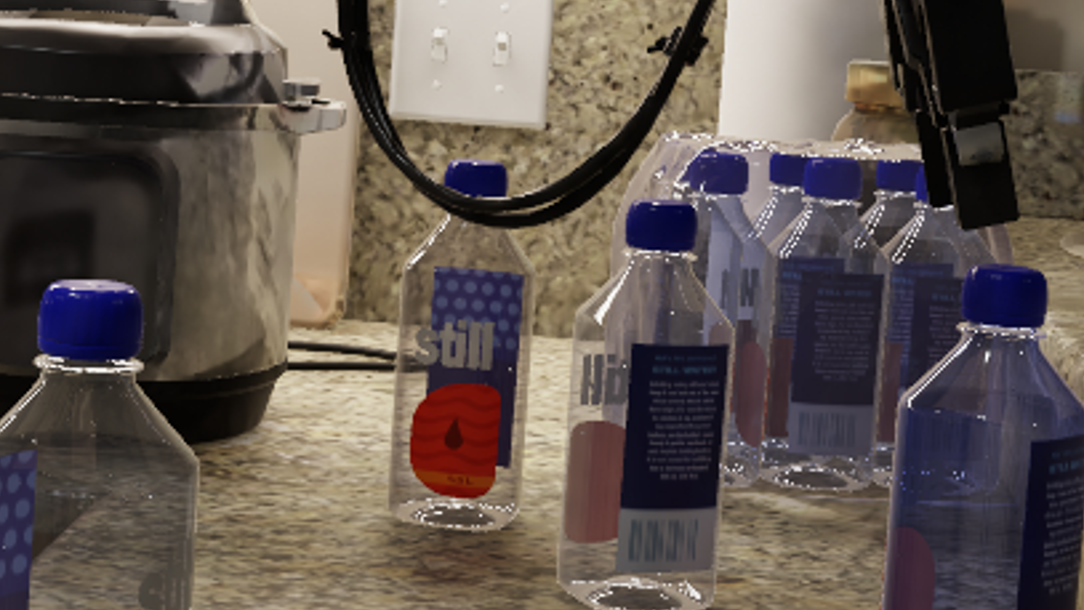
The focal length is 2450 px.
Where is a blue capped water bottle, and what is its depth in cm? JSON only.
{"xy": [675, 390], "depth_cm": 106.6}
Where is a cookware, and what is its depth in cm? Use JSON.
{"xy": [70, 54], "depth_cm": 130.3}
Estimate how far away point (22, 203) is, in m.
1.295
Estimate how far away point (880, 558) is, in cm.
120.9
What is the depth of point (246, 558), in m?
1.132
